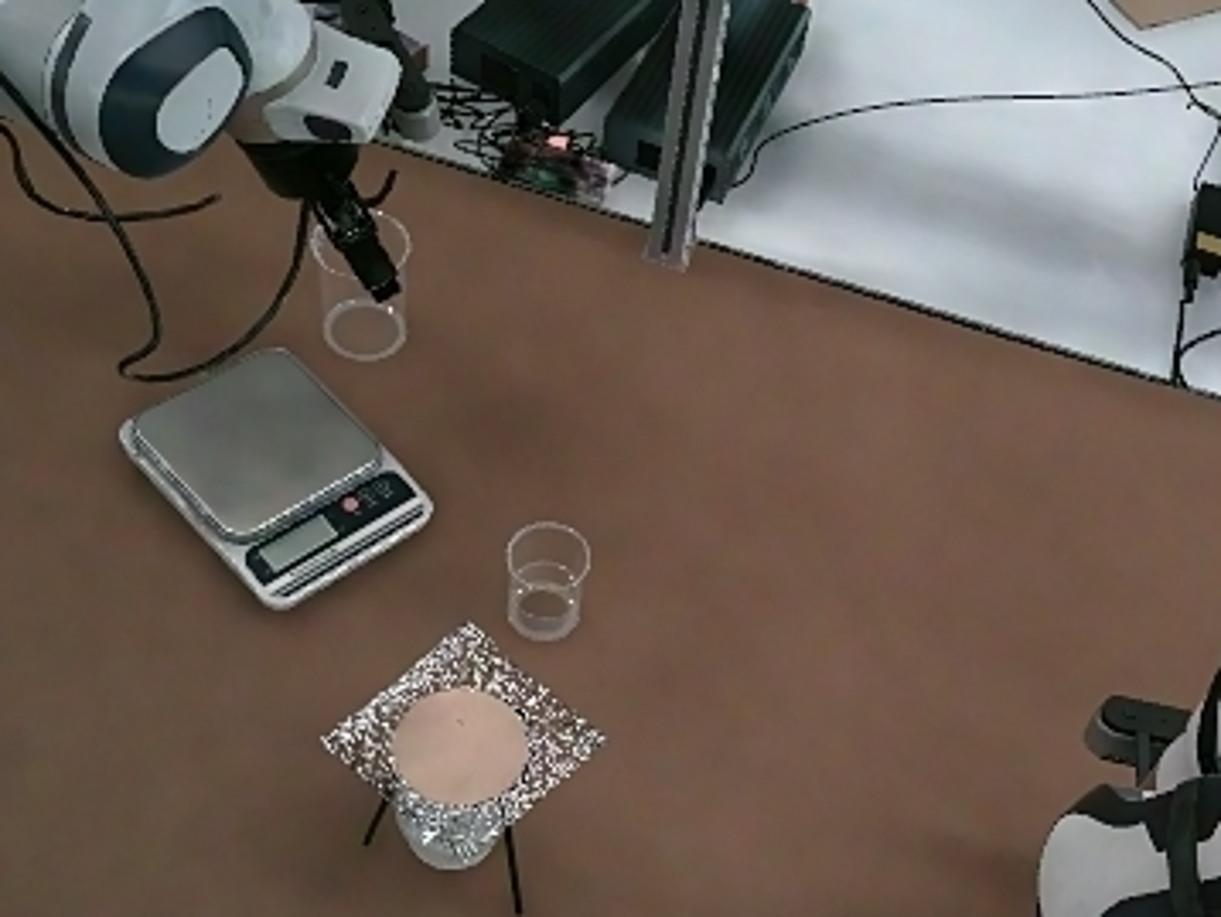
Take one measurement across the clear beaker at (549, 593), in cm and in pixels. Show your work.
Actual size ≈ 8.6 cm
Edges: (549, 522), (549, 640)
Size in the image = 640 - 522 = 118 px
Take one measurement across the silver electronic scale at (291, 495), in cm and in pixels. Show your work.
Actual size ≈ 14.5 cm
Edges: (204, 537), (345, 409)
Size in the image = √((345 - 204)² + (537 - 409)²) = 190 px
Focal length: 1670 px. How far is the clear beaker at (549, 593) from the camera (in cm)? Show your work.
Depth = focal length × actual size / size in the image = 1670 × 8.6 / 118 = 121.7 cm
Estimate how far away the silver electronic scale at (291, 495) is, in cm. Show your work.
Depth = focal length × actual size / size in the image = 1670 × 14.5 / 190 = 127.4 cm
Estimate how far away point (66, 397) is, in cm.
127.5
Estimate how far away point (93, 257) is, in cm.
135.7
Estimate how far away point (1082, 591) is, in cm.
132.4
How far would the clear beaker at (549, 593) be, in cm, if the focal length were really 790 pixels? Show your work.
Depth = focal length × actual size / size in the image = 790 × 8.6 / 118 = 57.6 cm
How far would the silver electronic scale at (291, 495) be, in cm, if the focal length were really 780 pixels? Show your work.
Depth = focal length × actual size / size in the image = 780 × 14.5 / 190 = 59.5 cm
